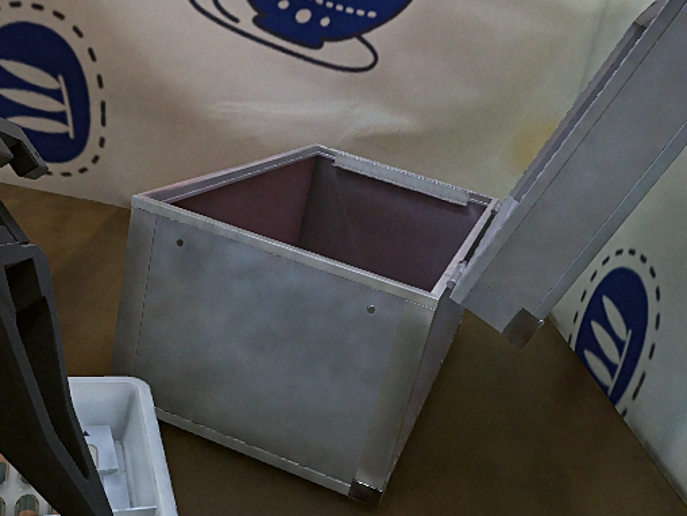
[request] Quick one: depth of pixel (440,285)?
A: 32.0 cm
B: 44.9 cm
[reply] A: 32.0 cm
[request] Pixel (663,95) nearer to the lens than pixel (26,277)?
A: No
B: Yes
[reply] A: No
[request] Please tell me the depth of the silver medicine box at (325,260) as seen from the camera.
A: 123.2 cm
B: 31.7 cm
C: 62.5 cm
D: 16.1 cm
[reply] B: 31.7 cm
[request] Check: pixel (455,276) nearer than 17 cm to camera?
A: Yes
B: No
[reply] B: No
